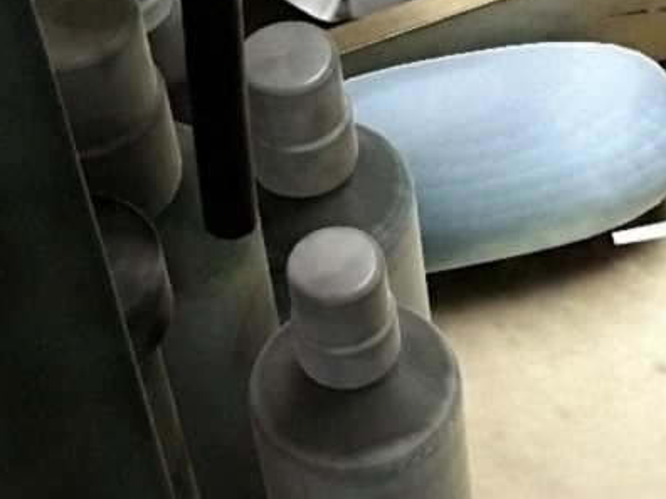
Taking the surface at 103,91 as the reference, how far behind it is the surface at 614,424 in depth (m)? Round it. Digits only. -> 0.12
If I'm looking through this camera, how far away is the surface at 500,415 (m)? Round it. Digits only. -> 0.46
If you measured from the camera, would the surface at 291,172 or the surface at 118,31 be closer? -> surface at 118,31
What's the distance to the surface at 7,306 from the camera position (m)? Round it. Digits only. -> 0.25
